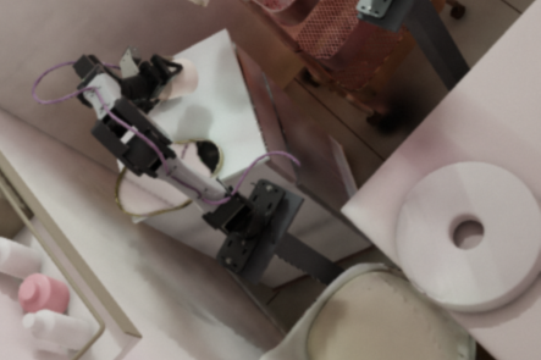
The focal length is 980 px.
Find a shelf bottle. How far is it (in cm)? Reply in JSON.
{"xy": [39, 328], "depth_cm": 137.9}
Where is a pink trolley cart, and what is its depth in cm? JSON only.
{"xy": [292, 5], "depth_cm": 238.2}
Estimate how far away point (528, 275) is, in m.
1.91
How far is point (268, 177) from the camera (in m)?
2.29
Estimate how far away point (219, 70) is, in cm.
230.5
